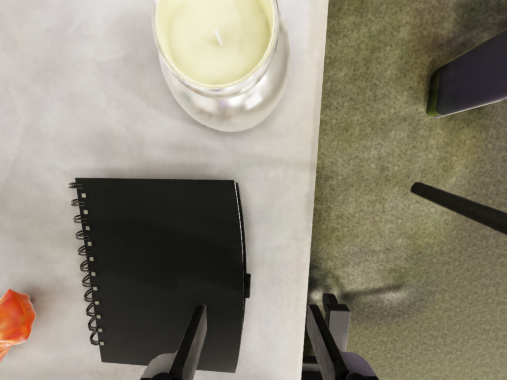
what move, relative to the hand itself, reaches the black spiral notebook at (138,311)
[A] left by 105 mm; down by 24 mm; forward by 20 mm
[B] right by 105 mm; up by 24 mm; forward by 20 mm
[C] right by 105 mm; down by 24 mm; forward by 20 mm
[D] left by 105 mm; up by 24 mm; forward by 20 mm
[A]
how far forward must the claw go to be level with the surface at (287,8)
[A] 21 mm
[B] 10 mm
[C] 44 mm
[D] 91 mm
[C]
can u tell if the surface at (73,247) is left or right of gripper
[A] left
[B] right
[A]
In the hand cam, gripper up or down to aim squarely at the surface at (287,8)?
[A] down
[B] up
[B]
